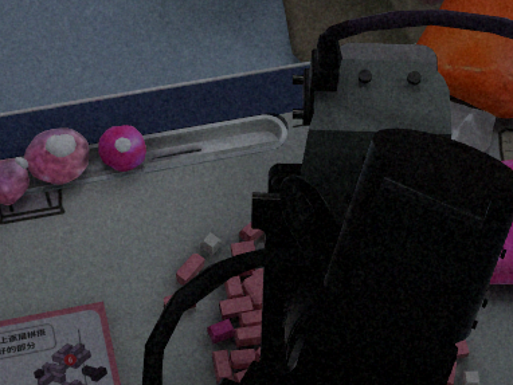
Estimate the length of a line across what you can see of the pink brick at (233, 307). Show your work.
True span ≈ 1.7 cm
Endpoints: (220, 310), (252, 304)
Span in pixels = √((252 − 220)² + (310 − 304)²) = 33 px
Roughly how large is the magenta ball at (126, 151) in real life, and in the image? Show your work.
True span ≈ 2.6 cm
Endpoints: (106, 131), (139, 164)
Span in pixels = √((139 − 106)² + (164 − 131)²) = 47 px
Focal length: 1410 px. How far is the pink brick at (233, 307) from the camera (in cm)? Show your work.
Depth = focal length × true span ÷ span in pixels = 1410 × 1.7 ÷ 33 = 72.6 cm
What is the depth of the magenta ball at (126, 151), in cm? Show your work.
Depth = focal length × true span ÷ span in pixels = 1410 × 2.6 ÷ 47 = 78.0 cm
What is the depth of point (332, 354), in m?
0.478
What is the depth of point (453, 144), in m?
0.515
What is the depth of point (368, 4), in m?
1.168
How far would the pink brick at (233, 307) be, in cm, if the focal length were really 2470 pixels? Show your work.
Depth = focal length × true span ÷ span in pixels = 2470 × 1.7 ÷ 33 = 127.2 cm
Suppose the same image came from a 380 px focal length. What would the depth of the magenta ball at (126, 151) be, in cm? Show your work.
Depth = focal length × true span ÷ span in pixels = 380 × 2.6 ÷ 47 = 21.0 cm
